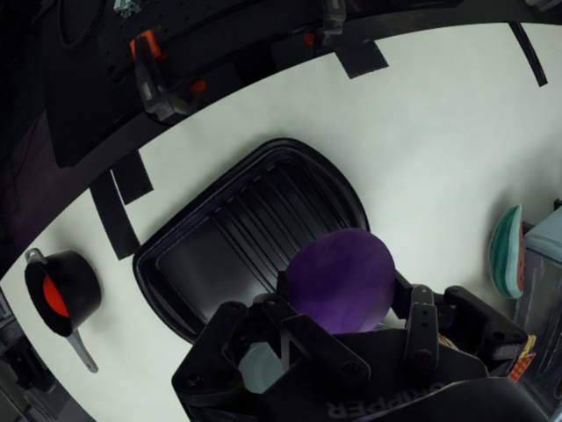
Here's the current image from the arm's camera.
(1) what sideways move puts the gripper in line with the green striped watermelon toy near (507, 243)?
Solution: Right by 22.4cm
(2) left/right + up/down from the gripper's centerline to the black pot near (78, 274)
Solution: Left by 31.0cm, then down by 5.0cm
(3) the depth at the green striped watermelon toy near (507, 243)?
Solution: 19.3cm
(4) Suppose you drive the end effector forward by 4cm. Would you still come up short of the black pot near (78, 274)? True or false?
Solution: True
